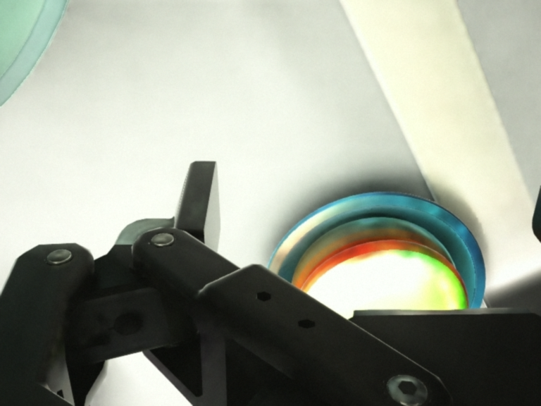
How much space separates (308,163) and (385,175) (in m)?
0.032

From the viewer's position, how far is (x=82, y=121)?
23.1 cm

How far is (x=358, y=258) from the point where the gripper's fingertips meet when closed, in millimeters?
60

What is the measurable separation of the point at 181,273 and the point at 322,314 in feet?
0.094

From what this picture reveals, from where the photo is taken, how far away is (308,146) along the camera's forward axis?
0.784 ft

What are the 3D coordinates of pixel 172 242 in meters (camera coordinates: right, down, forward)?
(-0.018, 0.007, 0.113)

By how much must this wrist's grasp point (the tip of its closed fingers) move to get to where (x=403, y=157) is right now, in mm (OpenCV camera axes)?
(25, -11, 72)

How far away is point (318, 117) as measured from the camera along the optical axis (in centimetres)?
23.3

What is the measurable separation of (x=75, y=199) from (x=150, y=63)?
6.7 centimetres

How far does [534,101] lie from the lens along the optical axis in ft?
0.763

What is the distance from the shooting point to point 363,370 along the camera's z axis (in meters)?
0.077

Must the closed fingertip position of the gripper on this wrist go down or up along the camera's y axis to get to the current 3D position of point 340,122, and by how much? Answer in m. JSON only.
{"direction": "up", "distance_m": 0.023}

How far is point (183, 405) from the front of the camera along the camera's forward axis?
1.017 ft

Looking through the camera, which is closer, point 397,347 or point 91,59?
point 397,347

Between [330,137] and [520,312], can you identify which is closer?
[520,312]

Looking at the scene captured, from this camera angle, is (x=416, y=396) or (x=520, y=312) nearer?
(x=416, y=396)

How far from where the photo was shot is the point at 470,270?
0.255 metres

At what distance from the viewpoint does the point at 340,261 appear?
0.226 m

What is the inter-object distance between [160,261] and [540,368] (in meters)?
0.063

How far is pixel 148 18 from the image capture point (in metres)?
0.212

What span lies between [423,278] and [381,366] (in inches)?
6.30

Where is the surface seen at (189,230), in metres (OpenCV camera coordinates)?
(-0.016, 0.005, 0.122)

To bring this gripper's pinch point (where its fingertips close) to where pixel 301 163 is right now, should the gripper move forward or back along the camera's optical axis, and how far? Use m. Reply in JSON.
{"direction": "forward", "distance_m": 0.072}

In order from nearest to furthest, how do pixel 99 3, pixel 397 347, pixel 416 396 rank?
pixel 416 396 < pixel 397 347 < pixel 99 3

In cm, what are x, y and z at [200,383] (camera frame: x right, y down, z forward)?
(-1.3, 3.4, 11.2)

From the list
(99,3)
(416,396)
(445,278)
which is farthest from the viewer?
(445,278)
